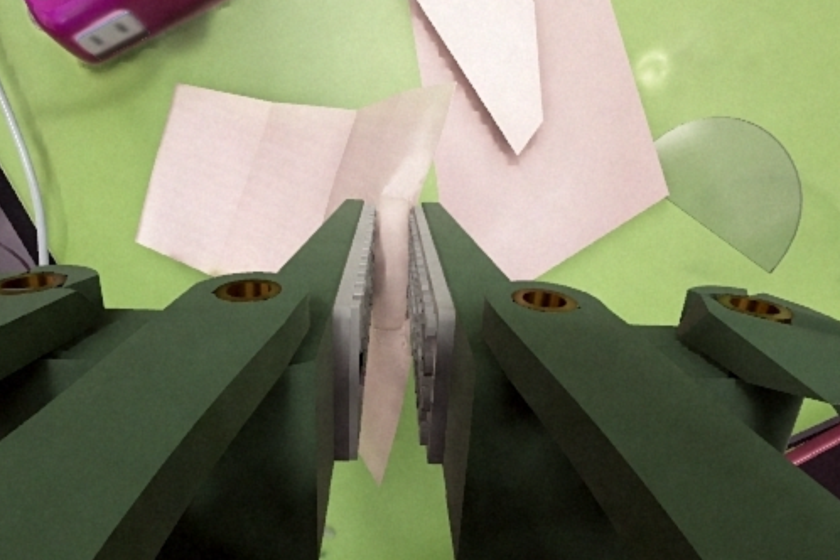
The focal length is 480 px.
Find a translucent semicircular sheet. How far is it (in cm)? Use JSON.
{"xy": [741, 159], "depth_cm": 24.3}
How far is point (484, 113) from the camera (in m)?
0.239
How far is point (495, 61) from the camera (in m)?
0.223
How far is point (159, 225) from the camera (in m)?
0.242
